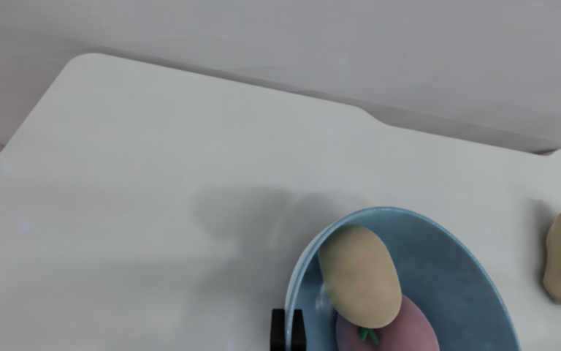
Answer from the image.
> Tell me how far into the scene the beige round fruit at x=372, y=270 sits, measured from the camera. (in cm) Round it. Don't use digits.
Ten centimetres.
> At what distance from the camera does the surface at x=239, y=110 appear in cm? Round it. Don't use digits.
Twenty-four centimetres.
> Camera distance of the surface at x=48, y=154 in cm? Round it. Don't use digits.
Eighteen centimetres.
